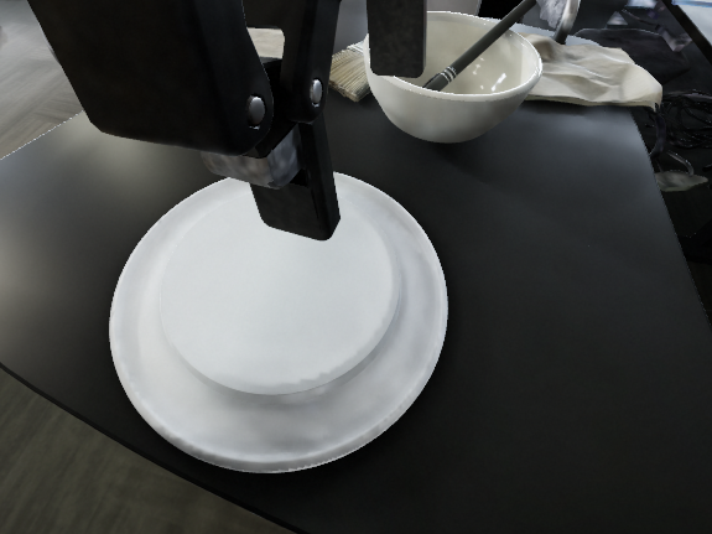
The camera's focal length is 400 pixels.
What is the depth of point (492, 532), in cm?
16.8
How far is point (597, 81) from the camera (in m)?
0.385
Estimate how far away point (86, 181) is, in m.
0.296
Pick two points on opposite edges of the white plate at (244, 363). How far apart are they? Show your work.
Actual size ≈ 18.4 cm
Opposite edges: (109, 332), (446, 316)
Size in the image = √((446 - 109)² + (332 - 316)²) = 337 px
